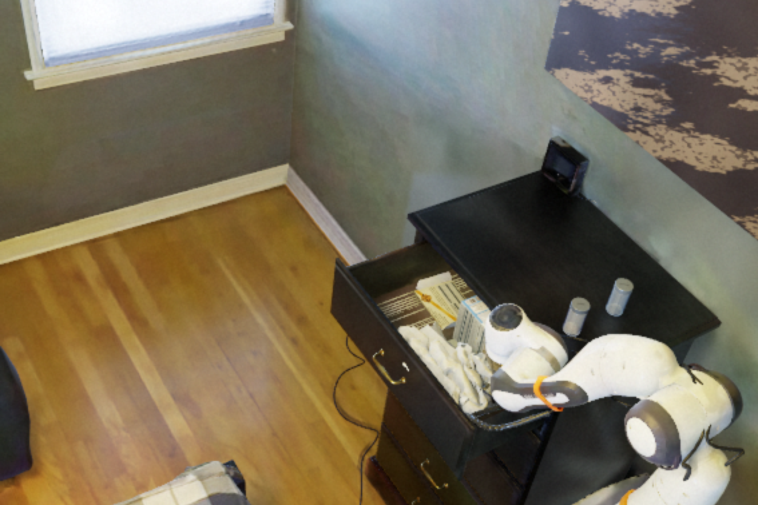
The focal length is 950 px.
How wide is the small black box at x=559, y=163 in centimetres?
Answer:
13 cm or so.
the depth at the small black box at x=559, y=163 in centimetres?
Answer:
261 cm from the camera.
